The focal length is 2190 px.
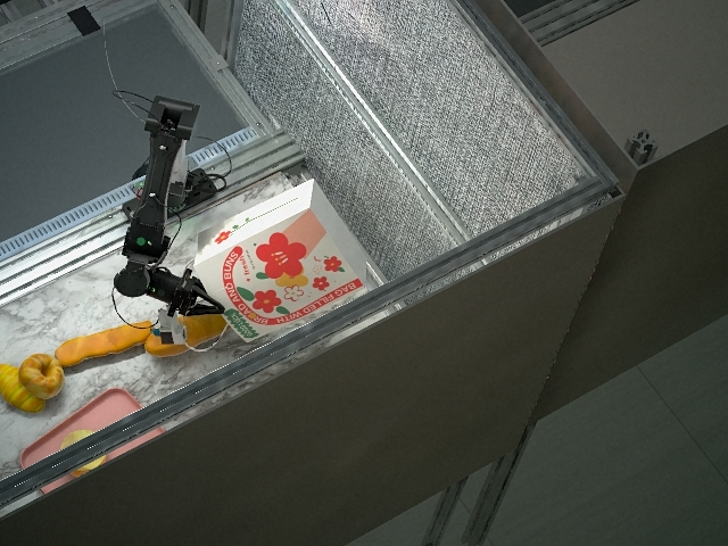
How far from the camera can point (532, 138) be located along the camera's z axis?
12.632 feet

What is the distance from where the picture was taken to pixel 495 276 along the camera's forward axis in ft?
11.993

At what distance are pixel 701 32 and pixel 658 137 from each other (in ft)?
1.084

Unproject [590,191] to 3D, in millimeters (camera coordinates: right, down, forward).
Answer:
(380, -136, 3667)

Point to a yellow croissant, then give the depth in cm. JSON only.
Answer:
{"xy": [9, 378], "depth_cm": 434.0}

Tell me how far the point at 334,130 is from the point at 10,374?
2.760 feet

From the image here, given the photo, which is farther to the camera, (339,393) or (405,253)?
(405,253)

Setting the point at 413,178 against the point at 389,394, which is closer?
the point at 389,394

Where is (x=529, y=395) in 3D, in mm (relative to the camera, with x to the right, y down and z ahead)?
(325, 240, 4292)

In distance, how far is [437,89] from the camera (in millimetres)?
4091

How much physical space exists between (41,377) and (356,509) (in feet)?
2.217

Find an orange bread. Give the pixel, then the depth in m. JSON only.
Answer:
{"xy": [130, 338], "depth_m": 4.426}

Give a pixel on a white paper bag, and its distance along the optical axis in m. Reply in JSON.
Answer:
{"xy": [239, 261], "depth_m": 4.252}

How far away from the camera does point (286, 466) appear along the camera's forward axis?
379.8 cm

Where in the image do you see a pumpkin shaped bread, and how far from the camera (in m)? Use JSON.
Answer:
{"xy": [48, 369], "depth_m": 4.355}

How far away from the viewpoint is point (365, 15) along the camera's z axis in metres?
4.212

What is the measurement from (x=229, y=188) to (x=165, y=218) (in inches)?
17.79

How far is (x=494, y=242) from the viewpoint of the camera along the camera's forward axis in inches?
141.29

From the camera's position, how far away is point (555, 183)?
12.645 ft

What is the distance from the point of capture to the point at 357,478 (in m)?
4.078

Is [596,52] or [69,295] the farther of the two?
[596,52]
